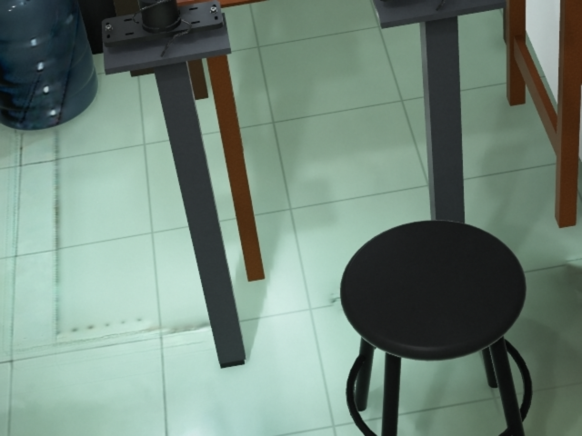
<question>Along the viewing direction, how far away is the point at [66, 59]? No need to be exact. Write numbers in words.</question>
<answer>Eleven feet.</answer>
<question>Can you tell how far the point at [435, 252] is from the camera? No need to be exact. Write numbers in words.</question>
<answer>Eight feet.</answer>
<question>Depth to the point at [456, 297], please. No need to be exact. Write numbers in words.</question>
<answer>Eight feet.</answer>
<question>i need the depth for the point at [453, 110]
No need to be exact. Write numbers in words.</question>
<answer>Eight feet.</answer>
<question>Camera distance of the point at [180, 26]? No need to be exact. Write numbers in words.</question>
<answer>Eight feet.</answer>
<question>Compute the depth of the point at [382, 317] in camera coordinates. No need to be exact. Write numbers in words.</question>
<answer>Eight feet.</answer>
